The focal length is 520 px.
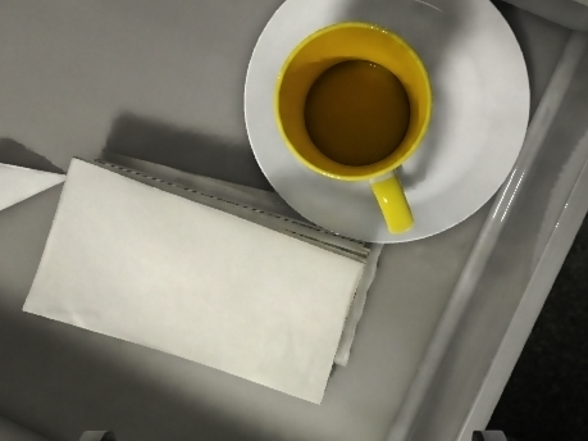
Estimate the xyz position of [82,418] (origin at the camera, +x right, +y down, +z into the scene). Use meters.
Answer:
(-0.155, 0.144, 0.420)

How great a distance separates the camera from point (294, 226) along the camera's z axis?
353mm

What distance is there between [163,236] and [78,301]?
71mm

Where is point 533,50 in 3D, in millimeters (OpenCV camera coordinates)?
(164, -116, 336)

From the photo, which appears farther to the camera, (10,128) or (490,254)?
(10,128)

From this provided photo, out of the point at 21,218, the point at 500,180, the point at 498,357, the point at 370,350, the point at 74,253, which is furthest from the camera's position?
the point at 21,218

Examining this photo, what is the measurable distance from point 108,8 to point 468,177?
0.283 m

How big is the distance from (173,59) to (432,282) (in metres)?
0.243

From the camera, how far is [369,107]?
34.5 cm

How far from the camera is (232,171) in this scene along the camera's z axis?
0.379m

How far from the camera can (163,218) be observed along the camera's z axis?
34.0 cm

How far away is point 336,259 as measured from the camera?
0.319 m

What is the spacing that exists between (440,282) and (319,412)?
0.127 meters

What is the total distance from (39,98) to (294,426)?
30.2 cm

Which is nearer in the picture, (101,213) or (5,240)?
(101,213)

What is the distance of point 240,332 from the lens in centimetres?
34.2

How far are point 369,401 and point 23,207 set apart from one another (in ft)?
0.950

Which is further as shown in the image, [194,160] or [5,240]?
[5,240]

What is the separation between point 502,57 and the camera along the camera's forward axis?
0.328 metres

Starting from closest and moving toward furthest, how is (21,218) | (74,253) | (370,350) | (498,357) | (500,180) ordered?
(498,357) < (500,180) < (74,253) < (370,350) < (21,218)

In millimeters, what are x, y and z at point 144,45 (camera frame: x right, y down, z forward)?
(-107, -127, 376)

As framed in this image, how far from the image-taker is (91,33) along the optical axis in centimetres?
38.1

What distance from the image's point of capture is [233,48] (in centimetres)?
36.7
